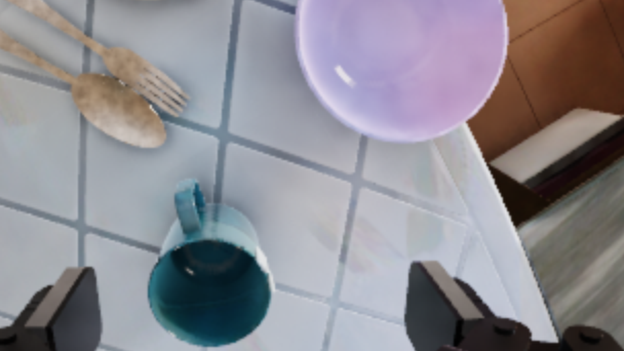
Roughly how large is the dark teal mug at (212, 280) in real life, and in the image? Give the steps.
True size ≈ 10.4 cm
Opposite edges: (193, 344), (234, 209)
Size in the image = √((234 − 193)² + (344 − 209)²) = 141 px
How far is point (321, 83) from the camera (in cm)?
38.0
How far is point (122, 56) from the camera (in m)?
0.401
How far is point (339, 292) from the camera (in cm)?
48.6
